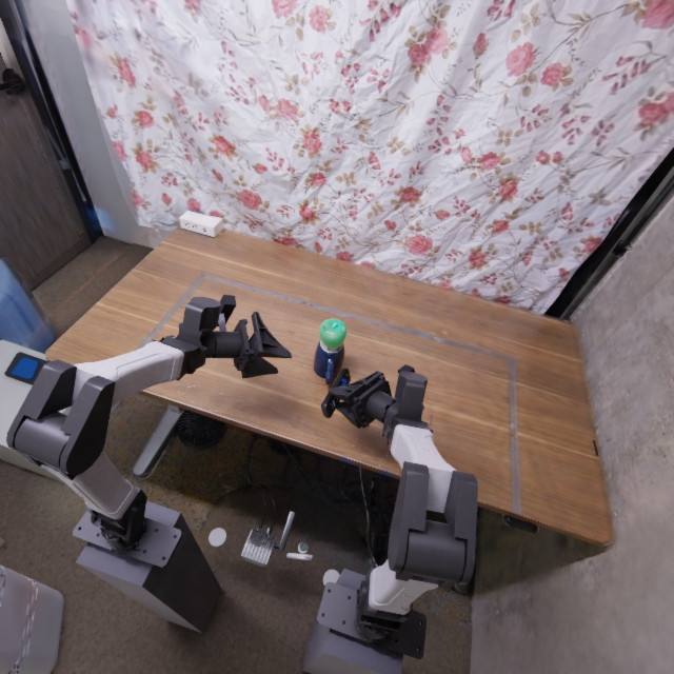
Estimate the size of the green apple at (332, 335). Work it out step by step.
Physical size ≈ 7.8 cm
Opposite edges: (332, 318), (332, 348)
Apparent size = 348 − 318 = 30 px
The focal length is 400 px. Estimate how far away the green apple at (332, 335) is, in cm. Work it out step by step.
Distance = focal length × physical size ÷ apparent size = 400 × 7.8 ÷ 30 = 104.0 cm
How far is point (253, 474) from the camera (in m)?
1.784
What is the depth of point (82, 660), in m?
1.312
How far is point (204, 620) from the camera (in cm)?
135.4
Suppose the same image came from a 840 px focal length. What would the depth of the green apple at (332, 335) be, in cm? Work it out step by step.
Distance = focal length × physical size ÷ apparent size = 840 × 7.8 ÷ 30 = 218.4 cm
